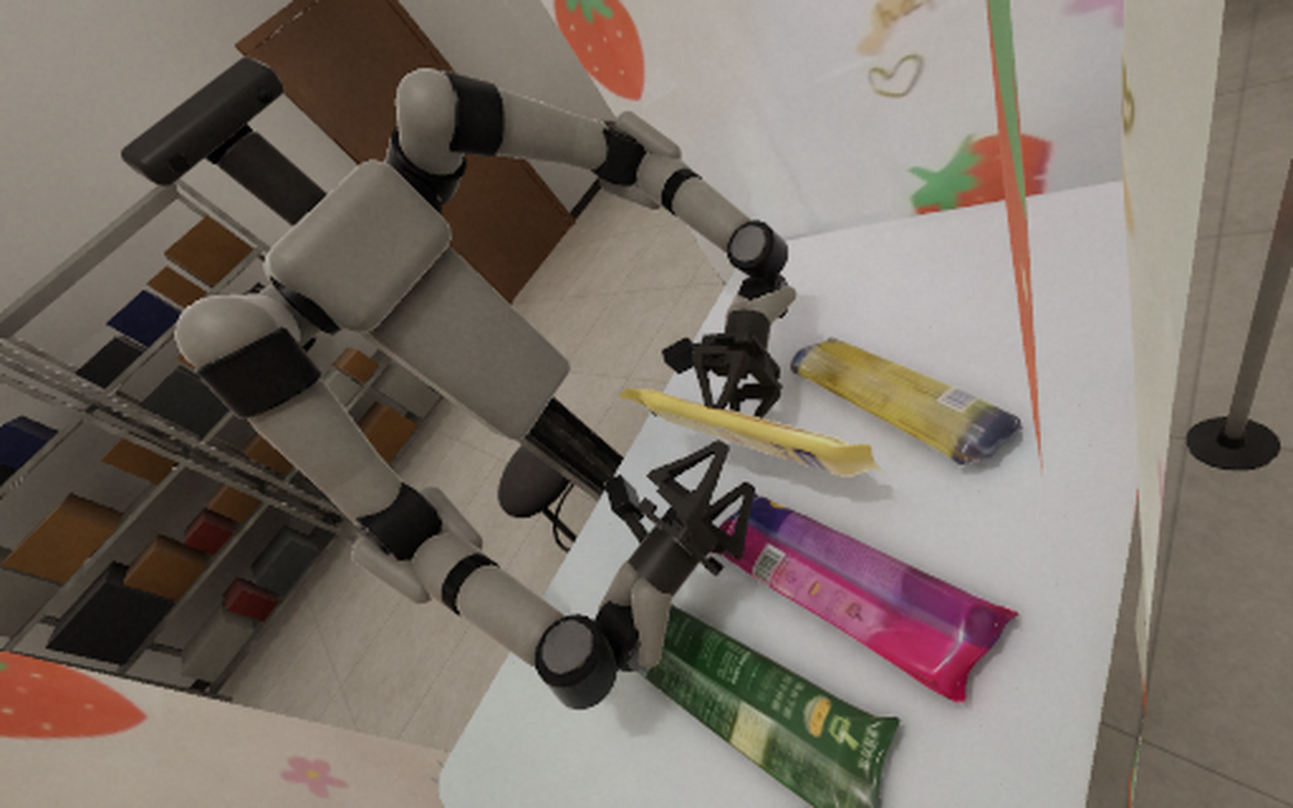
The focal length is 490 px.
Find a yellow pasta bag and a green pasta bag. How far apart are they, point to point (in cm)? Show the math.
Yellow pasta bag: pixel (703, 417), depth ≈ 55.2 cm
Green pasta bag: pixel (844, 756), depth ≈ 40.1 cm
Difference across the image ≈ 29.0 cm
Depth difference = 55.2 − 40.1 = 15.1 cm
Straight-line distance = √(difference across the image² + depth difference²) = √(29.0² + 15.1²) = 32.7 cm
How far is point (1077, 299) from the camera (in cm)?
54.2
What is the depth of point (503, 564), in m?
2.043
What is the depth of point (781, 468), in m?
0.633
